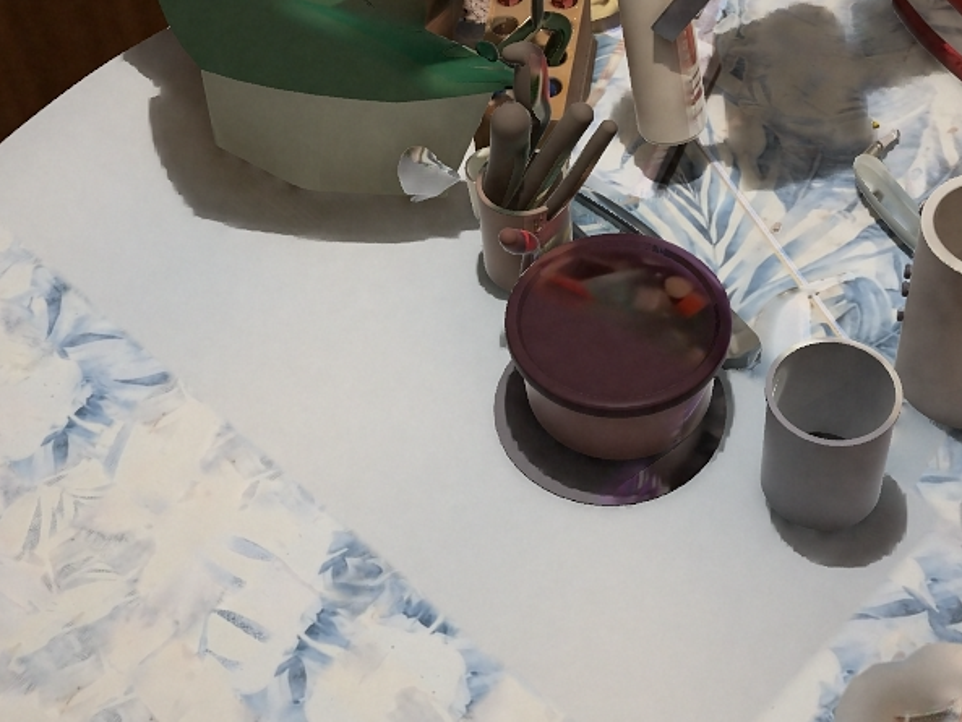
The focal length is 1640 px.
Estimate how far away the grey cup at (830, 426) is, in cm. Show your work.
Actual size ≈ 12.6 cm
Edges: (826, 530), (835, 337)
Size in pixels = √((835 − 826)² + (530 − 337)²) = 193 px
Distance = focal length × actual size / size in pixels = 1640 × 12.6 / 193 = 107.1 cm
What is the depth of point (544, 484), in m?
1.101
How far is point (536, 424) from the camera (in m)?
1.133
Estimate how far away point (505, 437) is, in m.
1.129
